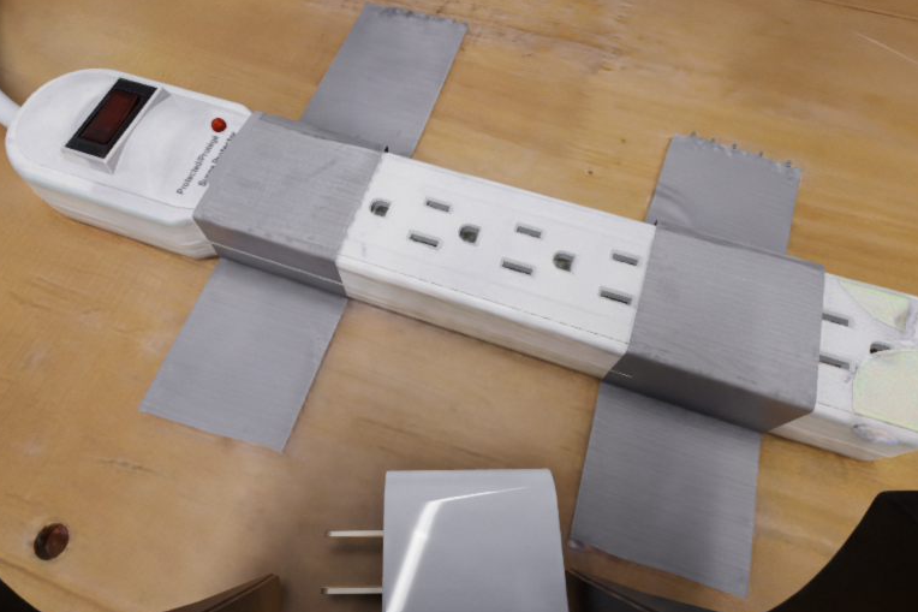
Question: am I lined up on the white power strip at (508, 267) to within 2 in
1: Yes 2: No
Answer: 2: No

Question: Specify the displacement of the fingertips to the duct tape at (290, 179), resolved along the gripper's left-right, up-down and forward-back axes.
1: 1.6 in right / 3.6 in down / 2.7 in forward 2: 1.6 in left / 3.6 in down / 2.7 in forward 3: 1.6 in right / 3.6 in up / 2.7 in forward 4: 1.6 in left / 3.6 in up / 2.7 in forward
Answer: 4: 1.6 in left / 3.6 in up / 2.7 in forward

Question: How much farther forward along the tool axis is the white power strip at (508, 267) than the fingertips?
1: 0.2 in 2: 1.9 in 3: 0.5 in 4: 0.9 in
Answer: 2: 1.9 in

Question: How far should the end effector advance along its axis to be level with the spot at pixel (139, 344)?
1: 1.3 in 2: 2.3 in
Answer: 2: 2.3 in

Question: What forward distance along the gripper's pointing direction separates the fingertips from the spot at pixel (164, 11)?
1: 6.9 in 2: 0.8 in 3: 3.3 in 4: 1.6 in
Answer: 1: 6.9 in

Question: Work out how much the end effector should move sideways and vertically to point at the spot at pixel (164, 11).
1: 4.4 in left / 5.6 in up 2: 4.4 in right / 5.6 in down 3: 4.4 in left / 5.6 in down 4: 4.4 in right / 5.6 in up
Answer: 1: 4.4 in left / 5.6 in up

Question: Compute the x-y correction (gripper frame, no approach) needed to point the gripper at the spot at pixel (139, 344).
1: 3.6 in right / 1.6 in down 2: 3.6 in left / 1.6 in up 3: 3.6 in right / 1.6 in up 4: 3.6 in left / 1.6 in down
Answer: 2: 3.6 in left / 1.6 in up

